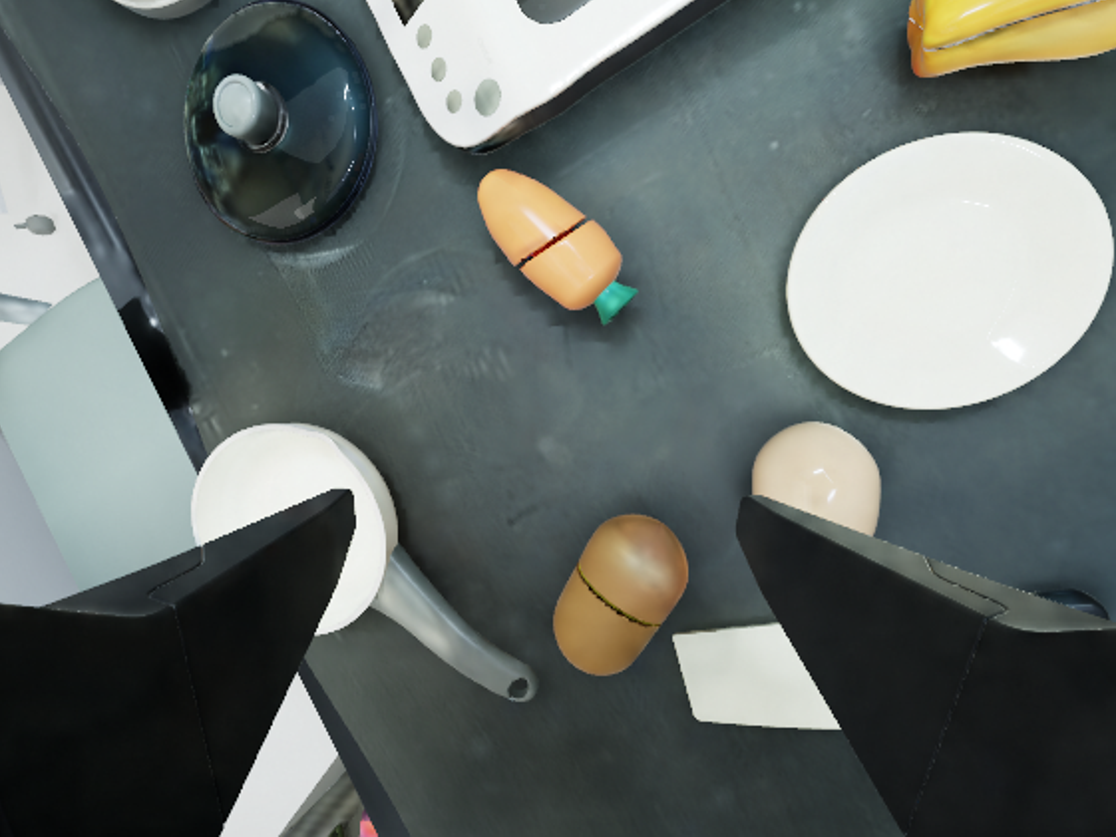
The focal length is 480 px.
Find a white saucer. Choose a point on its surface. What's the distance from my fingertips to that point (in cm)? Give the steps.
Where the fingertips would meet: at (546, 515), depth ≈ 11.0 cm
White saucer: at (918, 281), depth ≈ 18.6 cm
Ahead = object depth - fingertip depth = 18.6 - 11.0 = 7.6 cm
Right of the fingertips ≈ 14.9 cm
Down from the fingertips ≈ -7.3 cm
Total distance = sqrt(ahead^2 + right^2 + down^2) = sqrt(7.6^2 + 14.9^2 + (-7.3)^2) = 18.2 cm
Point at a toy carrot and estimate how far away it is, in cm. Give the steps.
Pixel: (577, 279)
Opposite edges: (557, 302), (614, 244)
Size in the image = sqrt((614 - 557)^2 + (302 - 244)^2) = 81 px
Real size ≈ 3.2 cm
Distance = focal length * real size / size in the image = 480 * 3.2 / 81 = 19.0 cm
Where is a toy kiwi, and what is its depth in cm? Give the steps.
Pixel: (645, 569)
Opposite edges: (610, 604), (664, 525)
Size in the image = sqrt((664 - 610)^2 + (604 - 525)^2) = 96 px
Real size ≈ 4.0 cm
Distance = focal length * real size / size in the image = 480 * 4.0 / 96 = 20.0 cm
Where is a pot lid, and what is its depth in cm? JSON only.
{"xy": [273, 122], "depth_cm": 23.1}
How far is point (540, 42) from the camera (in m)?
0.181
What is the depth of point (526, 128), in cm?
20.1
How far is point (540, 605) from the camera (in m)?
0.251
